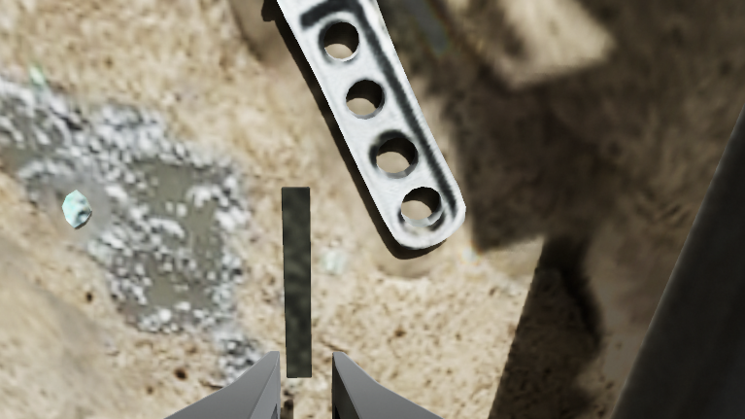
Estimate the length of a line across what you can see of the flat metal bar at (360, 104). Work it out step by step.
Physical size ≈ 2.7 cm
Endpoints: (335, 117), (407, 81)
Apparent size = sqrt((407 - 335)^2 + (117 - 81)^2) = 80 px
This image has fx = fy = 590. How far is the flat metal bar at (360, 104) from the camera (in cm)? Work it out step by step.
Distance = focal length * physical size / apparent size = 590 * 2.7 / 80 = 19.9 cm
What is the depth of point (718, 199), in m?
0.148
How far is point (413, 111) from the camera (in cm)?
20.0
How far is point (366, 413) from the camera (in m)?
0.097
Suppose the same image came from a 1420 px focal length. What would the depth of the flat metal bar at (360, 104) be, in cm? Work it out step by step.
Distance = focal length * physical size / apparent size = 1420 * 2.7 / 80 = 47.9 cm
